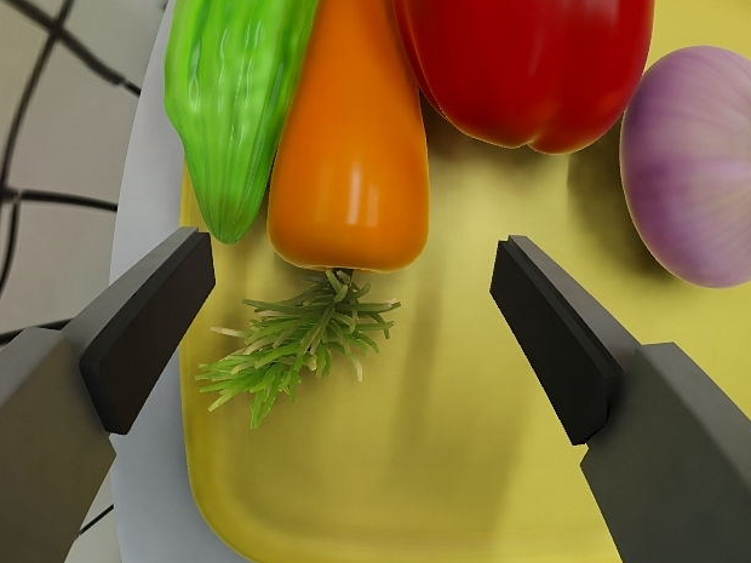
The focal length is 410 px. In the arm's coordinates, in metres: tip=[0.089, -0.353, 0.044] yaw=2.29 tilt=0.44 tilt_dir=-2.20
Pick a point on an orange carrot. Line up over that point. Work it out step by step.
Orange carrot: pixel (326, 174)
Spot straight below the gripper: (360, 262)
Gap right in the image ≈ -0.008 m
Gap up in the image ≈ 0.021 m
Image right, in the arm's axes = (cos(yaw), sin(yaw)) = (cos(2.29), sin(2.29)) = (-0.659, 0.752)
Image up, in the arm's axes = (-sin(yaw), cos(yaw)) = (-0.752, -0.659)
Move = gap right · image right + gap up · image up = -0.008 · (-0.659, 0.752) + 0.021 · (-0.752, -0.659) = (-0.011, -0.020) m
Goal = tip + move = (0.089, -0.353) + (-0.011, -0.020) = (0.078, -0.373) m
Length of the move = √((-0.011)² + (-0.020)²) = 0.023 m
Lined up already (within 0.02 m)? 0.023 ≥ 0.02, so no
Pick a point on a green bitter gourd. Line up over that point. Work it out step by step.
Green bitter gourd: pixel (229, 101)
Spot straight below the gripper: (360, 262)
Gap right in the image ≈ -0.035 m
Gap up in the image ≈ 0.041 m
Image right, in the arm's axes = (cos(yaw), sin(yaw)) = (cos(2.29), sin(2.29)) = (-0.659, 0.752)
Image up, in the arm's axes = (-sin(yaw), cos(yaw)) = (-0.752, -0.659)
Move = gap right · image right + gap up · image up = -0.035 · (-0.659, 0.752) + 0.041 · (-0.752, -0.659) = (-0.008, -0.053) m
Goal = tip + move = (0.089, -0.353) + (-0.008, -0.053) = (0.081, -0.406) m
Length of the move = √((-0.008)² + (-0.053)²) = 0.054 m
Lined up already (within 0.02 m)? 0.054 ≥ 0.02, so no
